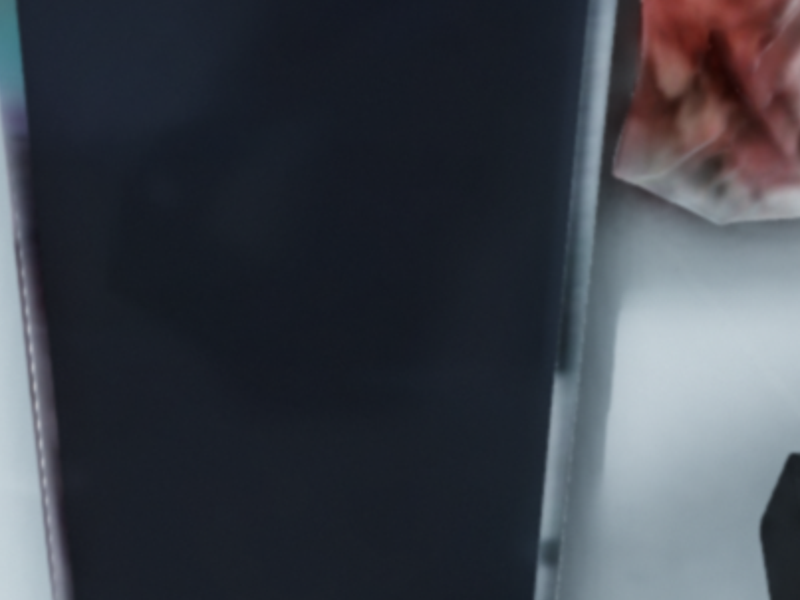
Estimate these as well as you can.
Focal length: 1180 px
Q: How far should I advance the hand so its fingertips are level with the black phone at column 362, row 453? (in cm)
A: roughly 2.7 centimeters
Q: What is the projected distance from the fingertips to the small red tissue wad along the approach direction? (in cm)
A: roughly 4.3 centimeters
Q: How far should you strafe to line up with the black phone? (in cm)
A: right 0.4 centimeters
